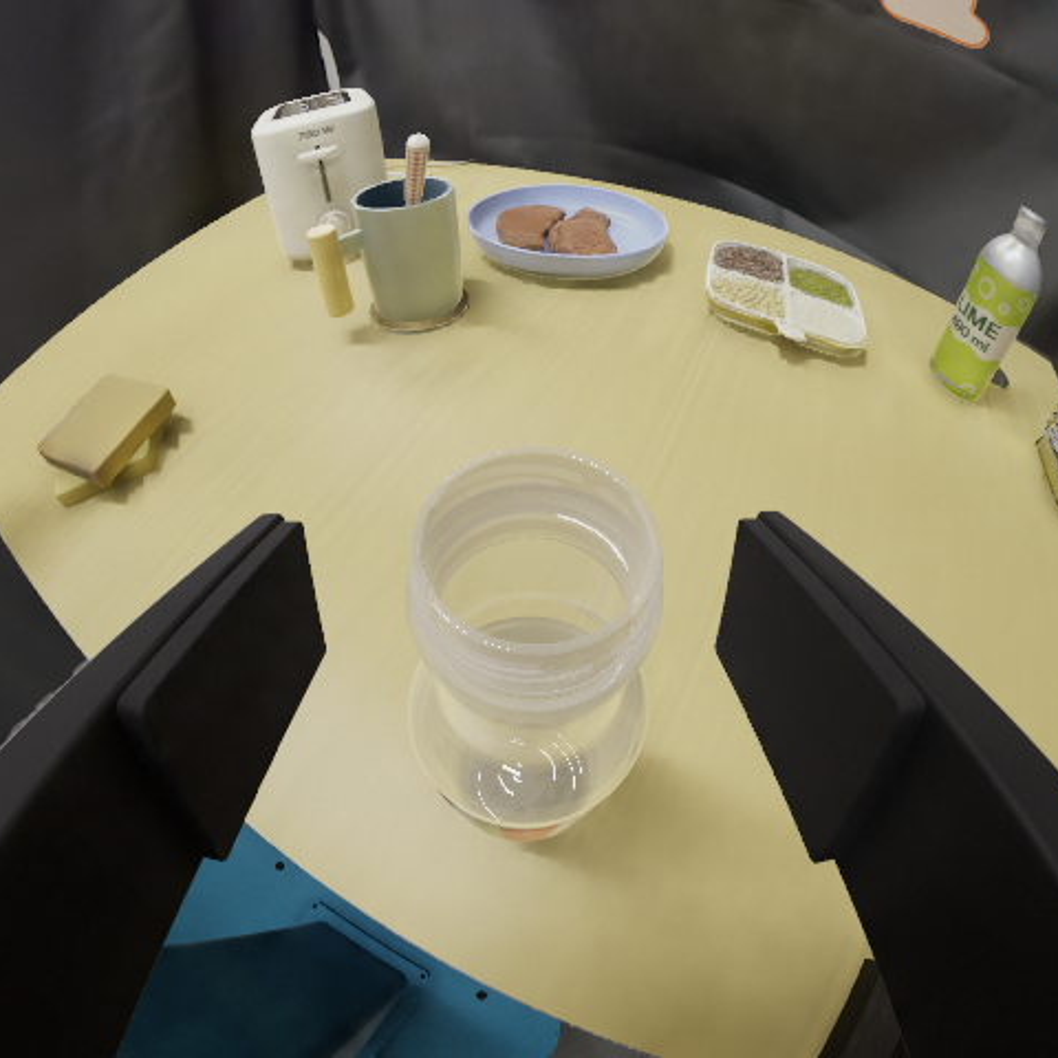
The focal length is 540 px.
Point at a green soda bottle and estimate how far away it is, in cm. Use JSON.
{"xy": [975, 344], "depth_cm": 31.9}
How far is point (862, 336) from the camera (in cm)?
38.4
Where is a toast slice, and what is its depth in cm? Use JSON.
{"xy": [142, 461], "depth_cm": 34.4}
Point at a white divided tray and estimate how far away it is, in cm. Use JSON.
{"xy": [765, 294], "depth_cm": 42.1}
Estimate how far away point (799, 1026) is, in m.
0.141
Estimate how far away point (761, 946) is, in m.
0.170
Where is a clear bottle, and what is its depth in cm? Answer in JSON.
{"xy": [512, 532], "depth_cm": 9.1}
